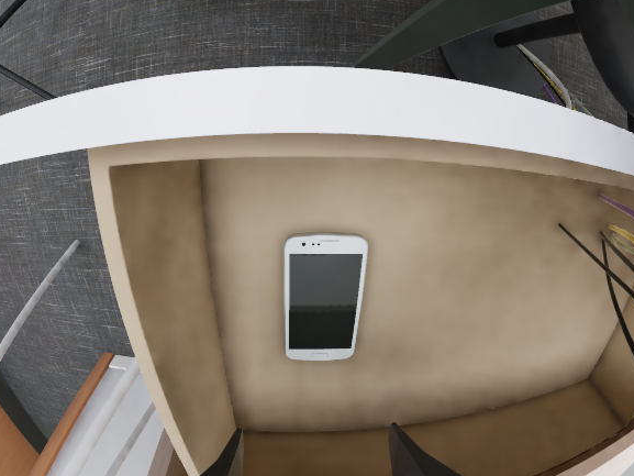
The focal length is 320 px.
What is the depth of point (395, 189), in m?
0.237
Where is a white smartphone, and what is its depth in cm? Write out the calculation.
Position in the image: (318, 274)
Edges: (283, 296), (362, 296)
Size in the image = 362 - 283 = 79 px
Actual size ≈ 6.7 cm
Depth = focal length × actual size / size in the image = 320 × 6.7 / 79 = 27.1 cm
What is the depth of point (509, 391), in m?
0.334
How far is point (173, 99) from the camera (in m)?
0.069
